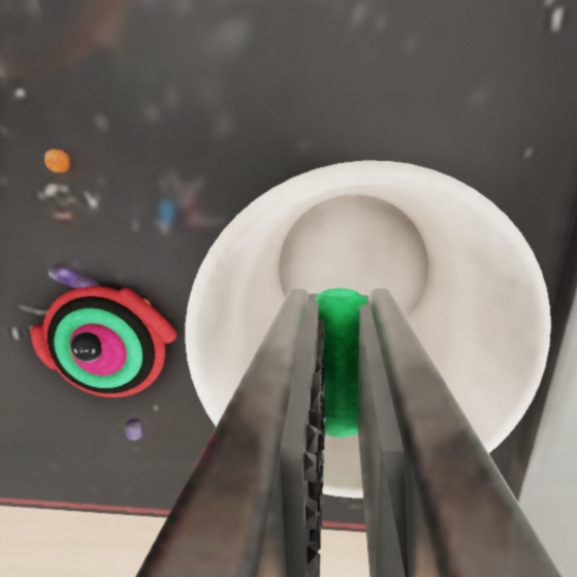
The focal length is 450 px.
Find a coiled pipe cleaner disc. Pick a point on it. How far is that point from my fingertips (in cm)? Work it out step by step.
Where the fingertips would meet: pixel (339, 351), depth ≈ 9.0 cm
Coiled pipe cleaner disc: pixel (71, 338), depth ≈ 15.1 cm
Forward = object depth - fingertip depth = 15.1 - 9.0 = 6.1 cm
Right of the fingertips ≈ -8.9 cm
Down from the fingertips ≈ -0.2 cm
Straight-line distance = √(forward² + right² + down²) = √(6.1² + (-8.9)² + (-0.2)²) = 10.8 cm
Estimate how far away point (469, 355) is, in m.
0.112
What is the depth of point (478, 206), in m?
0.075
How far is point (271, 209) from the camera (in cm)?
7.6
